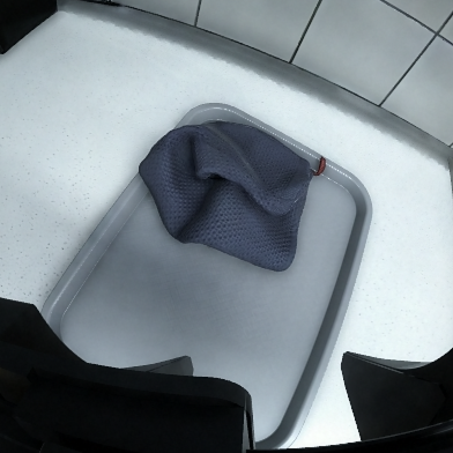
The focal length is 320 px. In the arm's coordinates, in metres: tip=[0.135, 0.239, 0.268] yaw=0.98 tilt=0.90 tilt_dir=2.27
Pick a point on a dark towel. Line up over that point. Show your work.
Dark towel: pixel (235, 185)
Going straight down, the gripper lands at: (205, 356)
Offset right in the image ≈ 0.021 m
Offset up in the image ≈ 0.190 m
Image right, in the arm's axes = (cos(yaw), sin(yaw)) = (cos(0.98), sin(0.98)) = (0.557, 0.830)
Image up, in the arm's axes = (-sin(yaw), cos(yaw)) = (-0.830, 0.557)
Move = offset right × image right + offset up × image up = 0.021 × (0.557, 0.830) + 0.190 × (-0.830, 0.557) = (-0.146, 0.123) m
Goal = tip + move = (0.135, 0.239) + (-0.146, 0.123) = (-0.011, 0.362) m
Length of the move = √((-0.146)² + 0.123²) = 0.191 m
Lined up before moving (within 0.02 m)? 0.191 ≥ 0.02, so no
